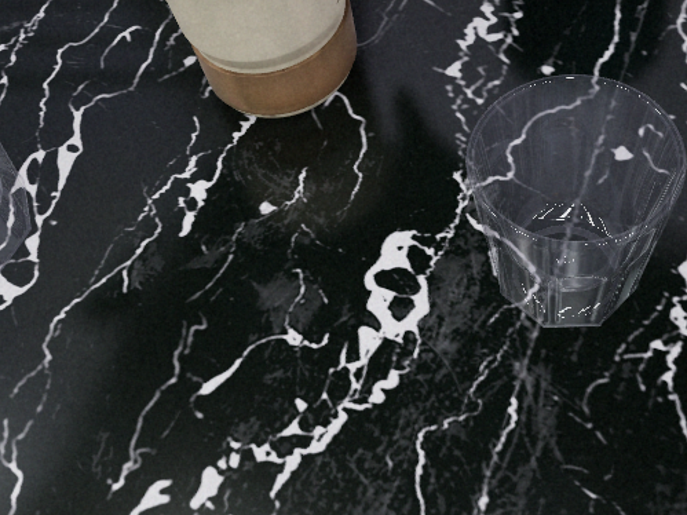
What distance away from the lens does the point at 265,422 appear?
34.5cm

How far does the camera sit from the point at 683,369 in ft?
1.092

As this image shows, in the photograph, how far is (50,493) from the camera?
344 mm

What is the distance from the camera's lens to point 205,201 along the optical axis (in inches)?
15.49

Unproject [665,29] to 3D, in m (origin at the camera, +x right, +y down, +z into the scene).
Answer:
(0.130, -0.093, 0.399)

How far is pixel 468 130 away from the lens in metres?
0.391

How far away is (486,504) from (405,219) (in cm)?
11.0

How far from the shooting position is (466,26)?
1.365 ft

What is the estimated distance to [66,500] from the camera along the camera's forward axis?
34.2cm

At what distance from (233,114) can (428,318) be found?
128 millimetres

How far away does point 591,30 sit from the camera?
405 mm

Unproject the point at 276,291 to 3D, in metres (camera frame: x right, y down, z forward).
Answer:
(-0.026, 0.013, 0.369)

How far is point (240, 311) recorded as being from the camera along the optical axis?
36.7 centimetres

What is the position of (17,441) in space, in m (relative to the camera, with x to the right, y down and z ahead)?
(-0.121, 0.068, 0.355)

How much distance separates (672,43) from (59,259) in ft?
0.862
